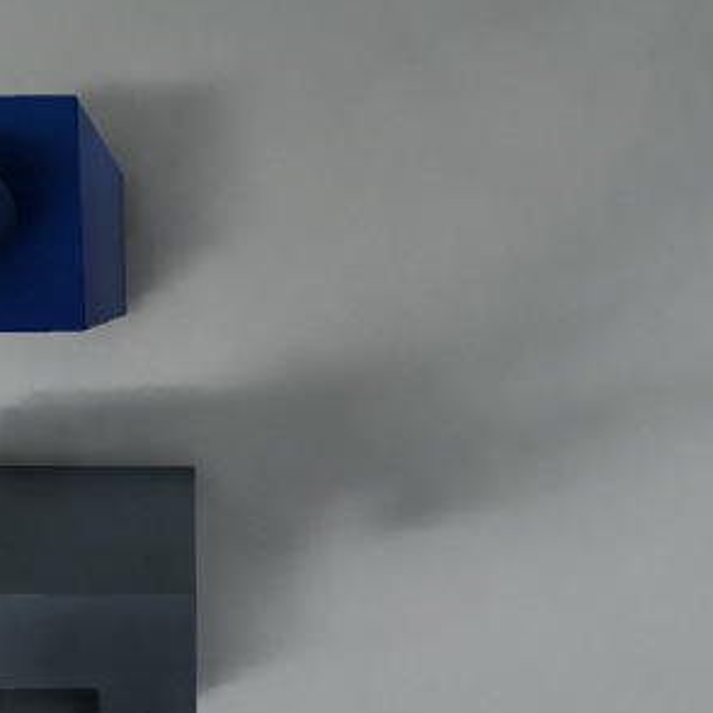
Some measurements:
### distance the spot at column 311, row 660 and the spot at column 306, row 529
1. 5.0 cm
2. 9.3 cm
1

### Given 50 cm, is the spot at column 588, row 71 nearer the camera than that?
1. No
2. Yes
2

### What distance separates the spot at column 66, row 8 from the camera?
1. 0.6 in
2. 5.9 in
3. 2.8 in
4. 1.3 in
2

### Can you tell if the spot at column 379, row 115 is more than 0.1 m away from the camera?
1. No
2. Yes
2

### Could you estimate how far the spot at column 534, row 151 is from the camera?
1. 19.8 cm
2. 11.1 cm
1

